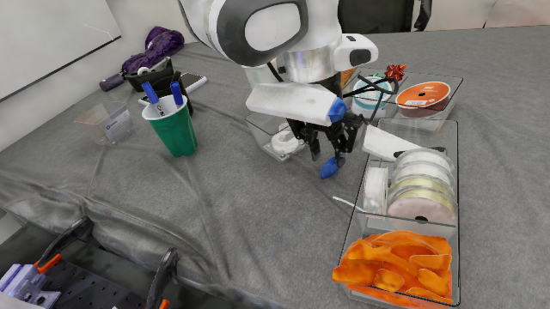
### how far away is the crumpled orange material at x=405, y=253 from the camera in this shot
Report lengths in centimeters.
42.5

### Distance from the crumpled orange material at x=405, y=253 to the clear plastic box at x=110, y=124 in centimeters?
73.1

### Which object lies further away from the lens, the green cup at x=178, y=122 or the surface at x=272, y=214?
green cup at x=178, y=122

